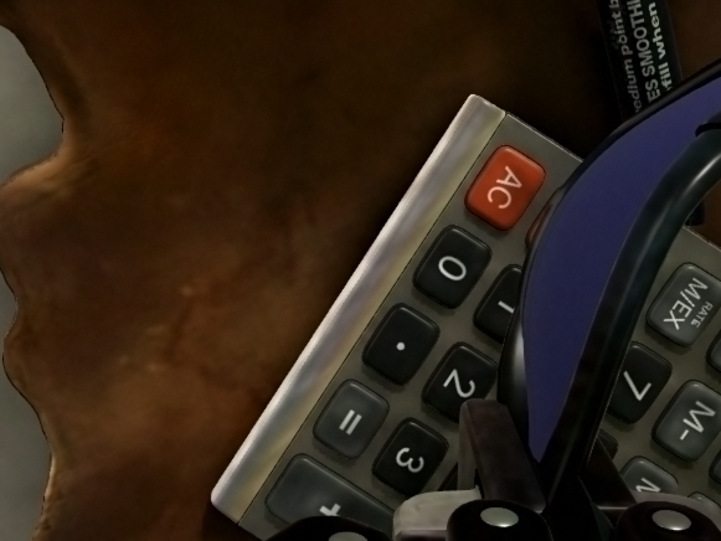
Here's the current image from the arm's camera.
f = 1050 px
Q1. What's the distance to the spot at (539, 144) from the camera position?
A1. I'd say 20 cm.

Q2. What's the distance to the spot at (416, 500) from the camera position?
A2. I'd say 14 cm.

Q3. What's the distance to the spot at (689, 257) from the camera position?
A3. I'd say 20 cm.

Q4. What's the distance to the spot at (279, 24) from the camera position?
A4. I'd say 19 cm.

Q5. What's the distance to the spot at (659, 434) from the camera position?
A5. I'd say 21 cm.

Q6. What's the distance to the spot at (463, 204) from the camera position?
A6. I'd say 20 cm.

